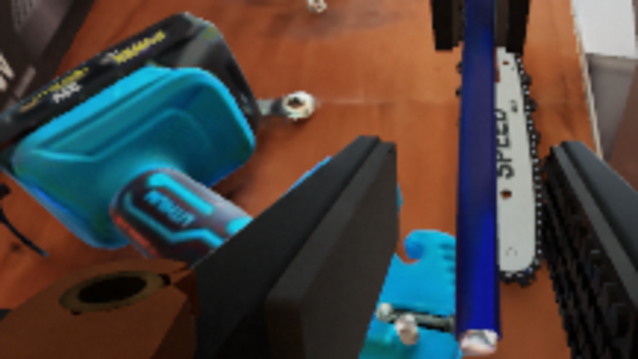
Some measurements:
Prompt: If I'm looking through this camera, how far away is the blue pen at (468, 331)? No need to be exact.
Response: About 10 cm from the camera.

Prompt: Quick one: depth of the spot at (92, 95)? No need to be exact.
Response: The spot at (92, 95) sits about 30 cm away.

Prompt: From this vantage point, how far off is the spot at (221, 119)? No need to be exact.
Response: That's 31 cm.

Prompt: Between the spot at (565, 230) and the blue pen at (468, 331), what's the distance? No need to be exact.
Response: Around 3 cm.

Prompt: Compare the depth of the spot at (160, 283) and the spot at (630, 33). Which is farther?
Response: The spot at (630, 33), it's more distant.

